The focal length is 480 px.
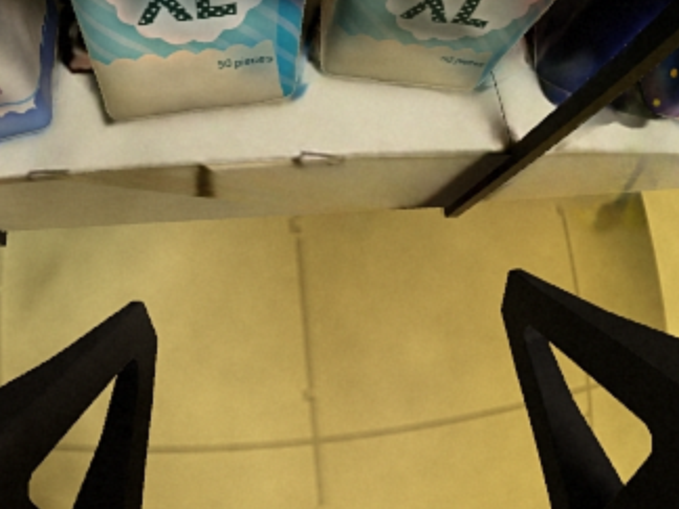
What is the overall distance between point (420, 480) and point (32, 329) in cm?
77.9

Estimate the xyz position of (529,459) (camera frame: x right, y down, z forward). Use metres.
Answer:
(0.394, 0.427, 0.873)

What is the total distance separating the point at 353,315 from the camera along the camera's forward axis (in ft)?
2.861

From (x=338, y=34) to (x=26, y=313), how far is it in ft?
2.409

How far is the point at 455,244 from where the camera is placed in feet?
3.084

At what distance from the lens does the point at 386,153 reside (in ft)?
2.107

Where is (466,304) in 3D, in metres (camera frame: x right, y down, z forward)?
(0.250, 0.101, 0.917)

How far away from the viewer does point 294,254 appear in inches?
34.48

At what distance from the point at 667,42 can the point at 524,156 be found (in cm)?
29.7

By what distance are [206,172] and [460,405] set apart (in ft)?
2.066

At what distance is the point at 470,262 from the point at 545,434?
87.1cm

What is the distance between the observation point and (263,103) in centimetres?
62.4

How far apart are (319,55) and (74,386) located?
2.183 feet

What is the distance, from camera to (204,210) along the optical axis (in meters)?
0.782

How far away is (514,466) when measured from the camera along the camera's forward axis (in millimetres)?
865

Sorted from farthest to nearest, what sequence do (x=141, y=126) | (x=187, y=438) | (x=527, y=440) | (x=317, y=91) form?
1. (x=527, y=440)
2. (x=187, y=438)
3. (x=317, y=91)
4. (x=141, y=126)

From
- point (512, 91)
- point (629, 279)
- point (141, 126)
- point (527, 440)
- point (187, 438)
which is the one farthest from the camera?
point (629, 279)

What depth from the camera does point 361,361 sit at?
85.7 cm

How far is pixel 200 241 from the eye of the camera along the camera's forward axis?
0.848 metres

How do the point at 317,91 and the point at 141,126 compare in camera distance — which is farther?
the point at 317,91

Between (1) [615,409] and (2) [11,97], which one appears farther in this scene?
(1) [615,409]

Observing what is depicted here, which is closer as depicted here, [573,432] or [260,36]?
[573,432]

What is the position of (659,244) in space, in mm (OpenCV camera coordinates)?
(835, -12, 1052)
